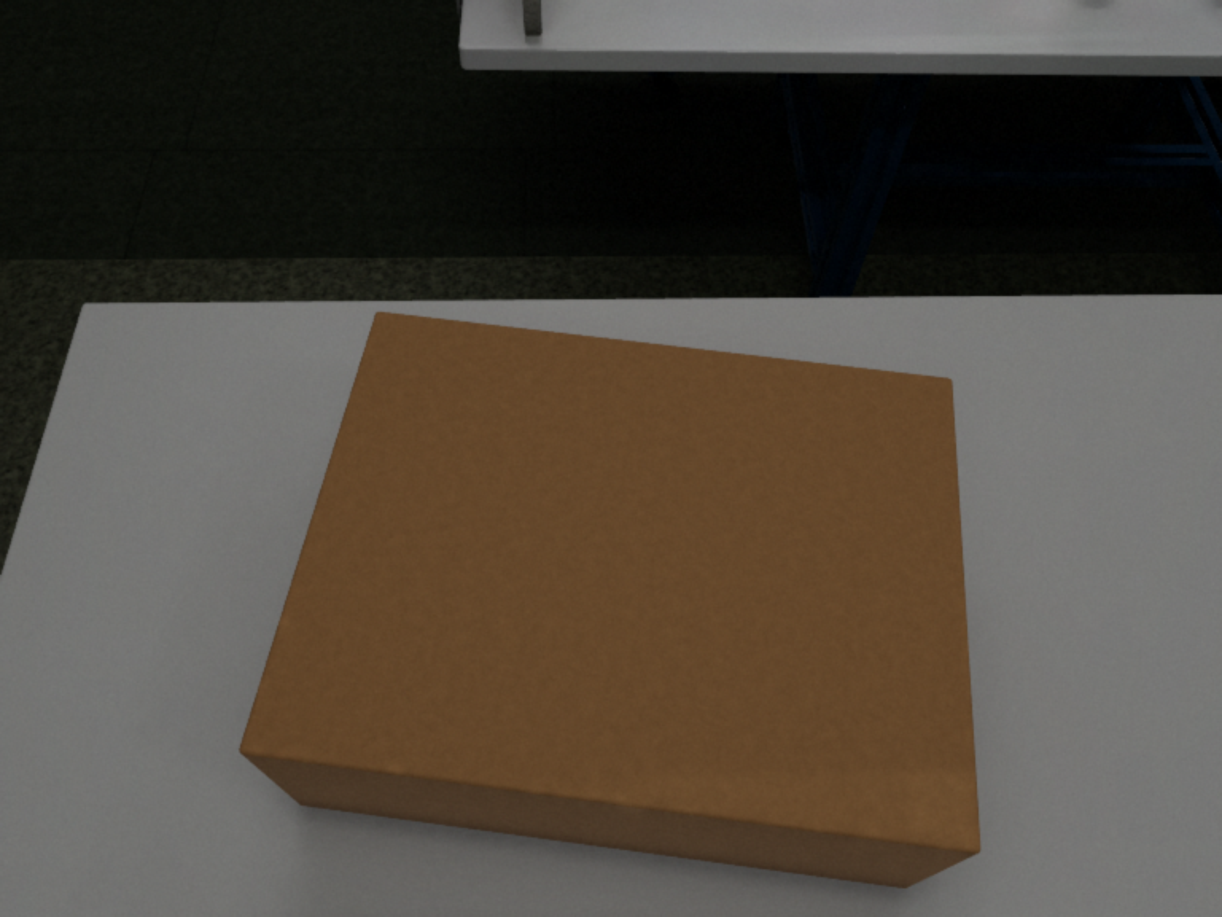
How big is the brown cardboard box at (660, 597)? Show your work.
Real span ≈ 25.9 cm
Endpoints: (300, 549), (967, 638)
Span in pixels = sqrt((967 - 300)^2 + (638 - 549)^2) = 673 px
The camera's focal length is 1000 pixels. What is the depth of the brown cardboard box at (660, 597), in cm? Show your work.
Depth = focal length * real span / span in pixels = 1000 * 25.9 / 673 = 38.5 cm
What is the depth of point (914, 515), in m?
0.405
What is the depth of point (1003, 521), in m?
0.506
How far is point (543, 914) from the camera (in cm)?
40.8
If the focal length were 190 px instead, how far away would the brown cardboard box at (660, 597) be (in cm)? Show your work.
Depth = focal length * real span / span in pixels = 190 * 25.9 / 673 = 7.3 cm
